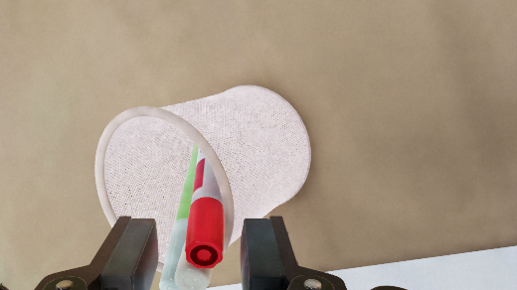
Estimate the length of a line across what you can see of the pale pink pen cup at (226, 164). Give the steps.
True size ≈ 12.6 cm
Opposite edges: (101, 204), (309, 138)
Size in the image = √((309 - 101)² + (204 - 138)²) = 218 px
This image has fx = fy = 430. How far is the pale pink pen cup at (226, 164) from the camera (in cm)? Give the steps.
Distance = focal length × true size / size in the image = 430 × 12.6 / 218 = 24.9 cm
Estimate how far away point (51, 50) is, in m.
0.379
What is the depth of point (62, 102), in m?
0.391
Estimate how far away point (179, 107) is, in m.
0.213
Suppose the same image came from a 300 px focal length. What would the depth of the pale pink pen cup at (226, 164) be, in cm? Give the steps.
Distance = focal length × true size / size in the image = 300 × 12.6 / 218 = 17.3 cm
